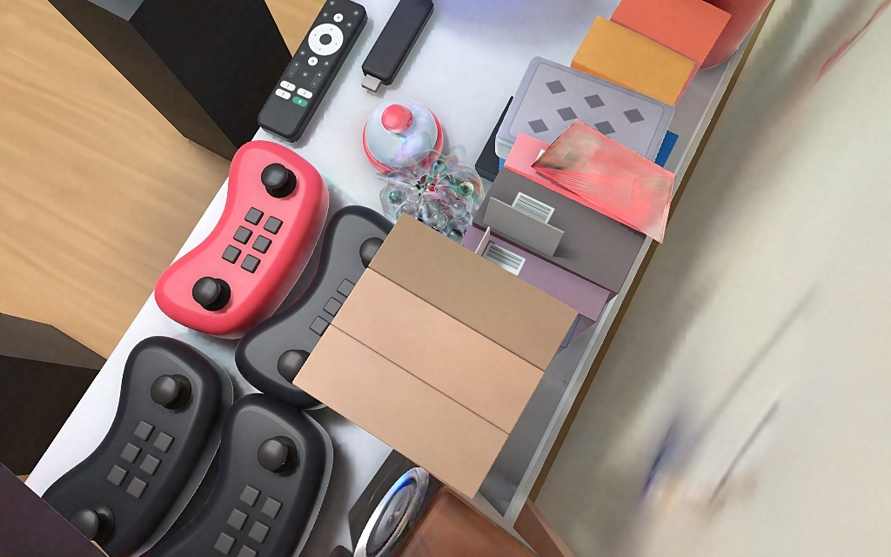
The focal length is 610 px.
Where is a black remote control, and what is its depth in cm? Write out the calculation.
Pixel: (312, 79)
Edge pixels: (293, 56), (333, 80)
Size in the image = sqrt((333 - 293)^2 + (80 - 56)^2) = 47 px
Actual size: about 3.8 cm
Depth = focal length * actual size / size in the image = 610 * 3.8 / 47 = 49.3 cm
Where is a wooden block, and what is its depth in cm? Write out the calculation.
Pixel: (351, 368)
Edge pixels: (311, 352), (490, 467)
Size in the image = sqrt((490 - 311)^2 + (467 - 352)^2) = 213 px
Actual size: about 7.5 cm
Depth = focal length * actual size / size in the image = 610 * 7.5 / 213 = 21.5 cm
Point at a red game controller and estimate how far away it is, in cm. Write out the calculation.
Pixel: (252, 224)
Edge pixels: (196, 330), (303, 157)
Size in the image = sqrt((303 - 196)^2 + (330 - 157)^2) = 203 px
Actual size: about 14.7 cm
Depth = focal length * actual size / size in the image = 610 * 14.7 / 203 = 44.2 cm
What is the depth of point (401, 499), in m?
0.336
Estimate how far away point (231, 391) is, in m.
0.439
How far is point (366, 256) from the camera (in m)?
0.417
